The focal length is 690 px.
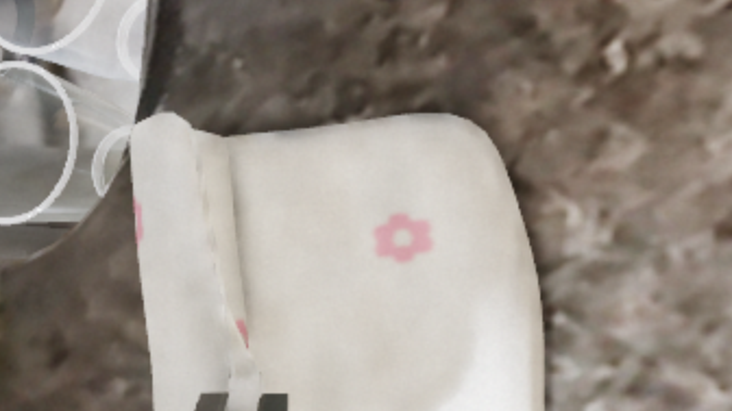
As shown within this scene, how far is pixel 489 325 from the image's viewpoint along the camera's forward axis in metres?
0.224

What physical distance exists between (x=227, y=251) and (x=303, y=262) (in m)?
0.027

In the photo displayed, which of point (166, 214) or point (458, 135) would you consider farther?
point (458, 135)

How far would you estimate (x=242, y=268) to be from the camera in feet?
0.801

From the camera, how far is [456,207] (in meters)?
0.228

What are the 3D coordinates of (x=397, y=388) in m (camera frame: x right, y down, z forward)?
(0.010, 0.060, 0.229)

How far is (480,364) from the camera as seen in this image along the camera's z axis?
0.735ft

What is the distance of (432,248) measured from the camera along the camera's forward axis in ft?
0.752

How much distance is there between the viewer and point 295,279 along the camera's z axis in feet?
0.785

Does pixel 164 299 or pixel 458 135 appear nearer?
pixel 164 299

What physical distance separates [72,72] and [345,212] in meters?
0.299

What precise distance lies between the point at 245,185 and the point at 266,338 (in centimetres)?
5.5

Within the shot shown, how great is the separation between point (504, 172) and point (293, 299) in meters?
0.082

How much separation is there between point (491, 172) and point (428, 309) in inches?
1.90

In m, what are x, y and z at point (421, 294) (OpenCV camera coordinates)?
(0.017, 0.029, 0.229)

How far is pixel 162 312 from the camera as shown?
7.41 inches

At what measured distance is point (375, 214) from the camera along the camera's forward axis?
23.5cm

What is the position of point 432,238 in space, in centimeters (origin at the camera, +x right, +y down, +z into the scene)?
(2.1, 1.1, 22.9)

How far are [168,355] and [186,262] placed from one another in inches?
1.38

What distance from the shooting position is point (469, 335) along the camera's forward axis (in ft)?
0.738
